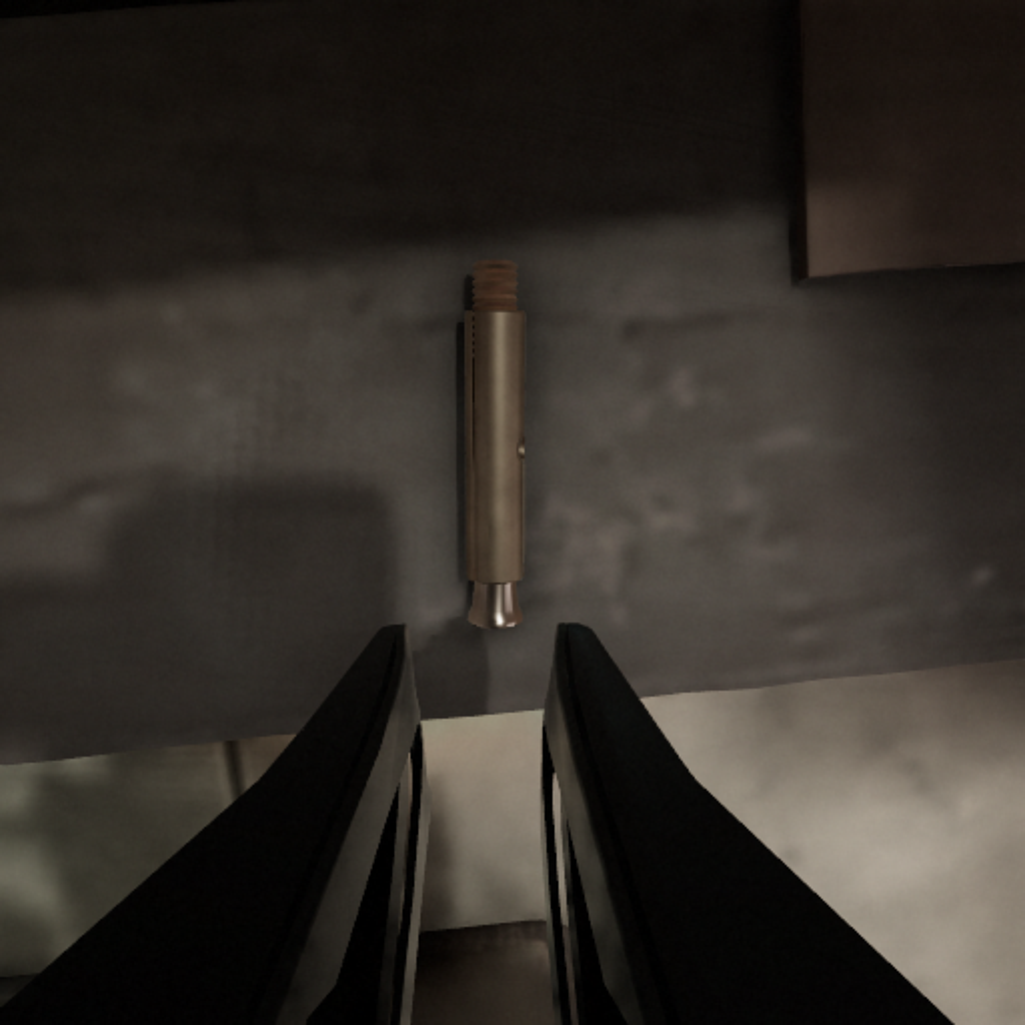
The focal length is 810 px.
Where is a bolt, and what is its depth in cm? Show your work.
Pixel: (499, 429)
Edges: (495, 260), (495, 628)
Size in the image = 628 − 260 = 368 px
Physical size ≈ 5.9 cm
Depth = focal length × physical size / size in the image = 810 × 5.9 / 368 = 13.0 cm
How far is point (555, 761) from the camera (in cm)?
8.3
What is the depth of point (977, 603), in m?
0.148
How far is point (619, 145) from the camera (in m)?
0.131
